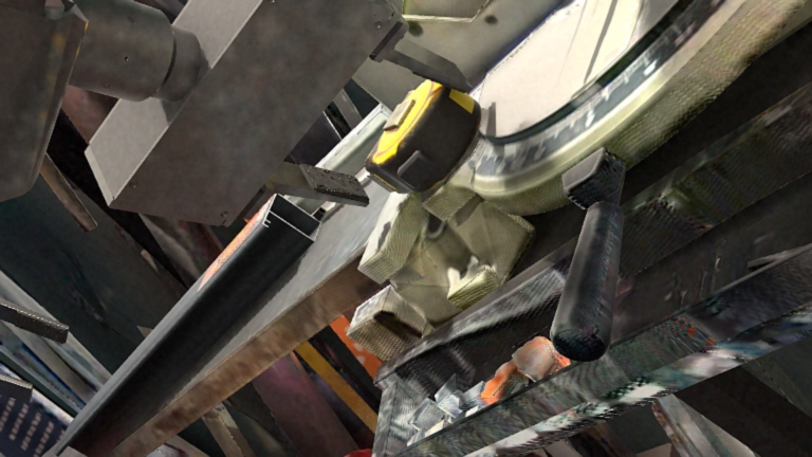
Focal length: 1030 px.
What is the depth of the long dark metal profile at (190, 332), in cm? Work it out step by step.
Physical size: about 5.2 cm
Edge pixels: (168, 312), (209, 349)
Apparent size = sqrt((209 - 168)^2 + (349 - 312)^2) = 55 px
Distance from the camera = focal length * physical size / apparent size = 1030 * 5.2 / 55 = 97.4 cm
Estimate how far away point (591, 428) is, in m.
1.292
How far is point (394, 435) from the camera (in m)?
0.690
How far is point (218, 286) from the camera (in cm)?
91.0
